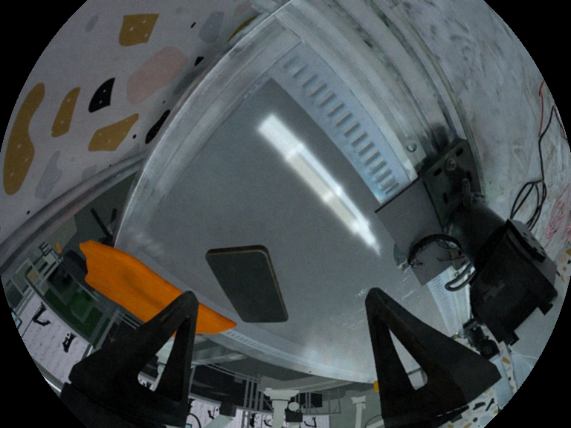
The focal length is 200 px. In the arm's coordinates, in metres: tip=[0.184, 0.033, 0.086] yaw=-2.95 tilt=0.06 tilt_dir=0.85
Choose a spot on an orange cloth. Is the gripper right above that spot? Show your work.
Orange cloth: at (124, 271)
Spot straight below the gripper: (287, 201)
Error right in the image ≈ -0.277 m
Error up in the image ≈ -0.125 m
Image right, in the arm's axes = (cos(yaw), sin(yaw)) = (cos(-2.95), sin(-2.95)) = (-0.982, -0.190)
Image up, in the arm's axes = (-sin(yaw), cos(yaw)) = (0.190, -0.982)
Move = error right × image right + error up × image up = -0.277 × (-0.982, -0.190) + (-0.125) × (0.190, -0.982) = (0.248, 0.175) m
Goal = tip + move = (0.184, 0.033) + (0.248, 0.175) = (0.432, 0.208) m
Length of the move = √(0.248² + 0.175²) = 0.304 m
Lined up (within 0.02 m)? 0.304 ≥ 0.02, so no
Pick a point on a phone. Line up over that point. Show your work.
Phone: at (247, 296)
Spot straight below the gripper: (287, 201)
Error right in the image ≈ -0.053 m
Error up in the image ≈ -0.137 m
Image right, in the arm's axes = (cos(yaw), sin(yaw)) = (cos(-2.95), sin(-2.95)) = (-0.982, -0.190)
Image up, in the arm's axes = (-sin(yaw), cos(yaw)) = (0.190, -0.982)
Move = error right × image right + error up × image up = -0.053 × (-0.982, -0.190) + (-0.137) × (0.190, -0.982) = (0.026, 0.145) m
Goal = tip + move = (0.184, 0.033) + (0.026, 0.145) = (0.210, 0.178) m
Length of the move = √(0.026² + 0.145²) = 0.147 m
Lined up before the move (within 0.02 m)? 0.147 ≥ 0.02, so no
